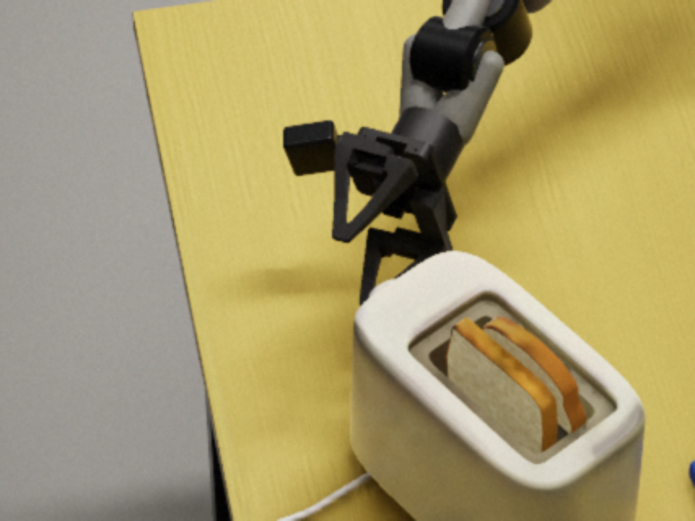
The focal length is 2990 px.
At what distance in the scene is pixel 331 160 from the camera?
239.2 centimetres

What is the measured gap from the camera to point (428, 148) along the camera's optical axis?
7.568 feet

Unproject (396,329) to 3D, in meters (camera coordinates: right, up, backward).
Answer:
(0.037, -0.052, -2.239)

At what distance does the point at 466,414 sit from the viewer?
2189 mm

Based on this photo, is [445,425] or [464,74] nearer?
[445,425]

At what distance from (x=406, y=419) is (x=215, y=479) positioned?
0.91 m

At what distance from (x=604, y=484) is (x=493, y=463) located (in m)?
0.09

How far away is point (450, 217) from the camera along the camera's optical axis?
7.780 ft

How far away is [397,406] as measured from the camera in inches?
87.91

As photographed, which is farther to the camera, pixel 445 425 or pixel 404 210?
pixel 404 210

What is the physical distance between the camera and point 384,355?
2.22 m

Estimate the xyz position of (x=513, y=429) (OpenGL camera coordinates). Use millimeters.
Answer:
(123, -125, -2212)

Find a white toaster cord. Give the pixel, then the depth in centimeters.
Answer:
(344,489), 234.1 centimeters

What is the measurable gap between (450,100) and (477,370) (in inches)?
10.21

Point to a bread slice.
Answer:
[524, 349]

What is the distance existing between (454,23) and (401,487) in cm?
37.0

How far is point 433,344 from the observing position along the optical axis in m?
2.24

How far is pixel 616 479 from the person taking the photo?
2202 millimetres

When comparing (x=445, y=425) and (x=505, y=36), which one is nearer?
(x=445, y=425)
